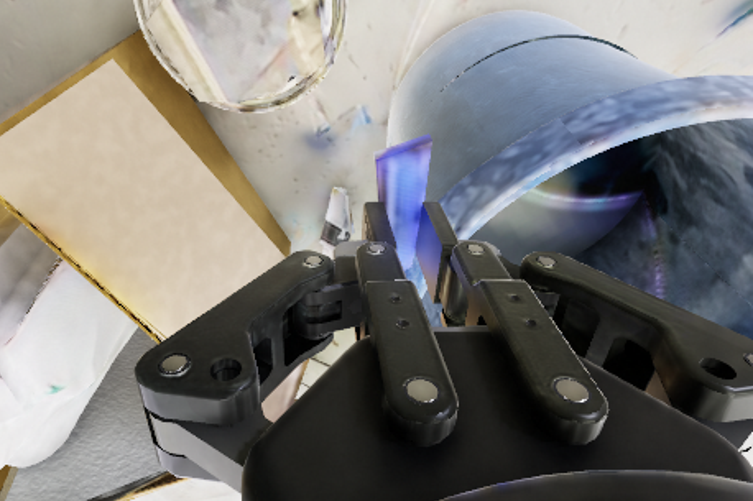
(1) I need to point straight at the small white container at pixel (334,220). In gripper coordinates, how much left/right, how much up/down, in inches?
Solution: left: 0.6 in, down: 5.8 in
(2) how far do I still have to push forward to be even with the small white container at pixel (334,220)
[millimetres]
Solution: approximately 319 mm
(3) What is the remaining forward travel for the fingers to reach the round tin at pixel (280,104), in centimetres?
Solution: approximately 23.7 cm
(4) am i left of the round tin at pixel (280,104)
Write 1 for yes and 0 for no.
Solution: 0
